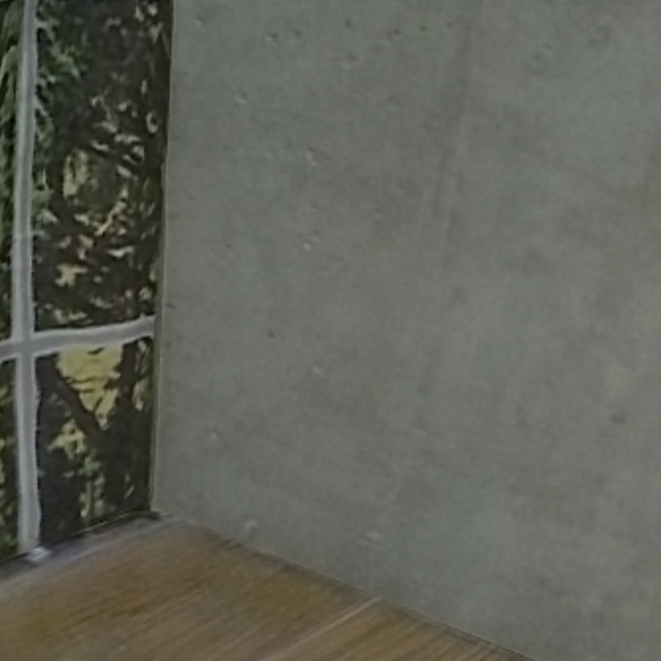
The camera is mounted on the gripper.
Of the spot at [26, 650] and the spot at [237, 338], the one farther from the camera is the spot at [237, 338].
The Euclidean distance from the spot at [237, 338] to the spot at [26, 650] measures 24.9cm.
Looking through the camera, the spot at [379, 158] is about 87.1cm away.
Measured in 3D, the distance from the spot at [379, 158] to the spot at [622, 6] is 16.6cm.
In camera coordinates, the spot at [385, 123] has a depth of 86.6cm.
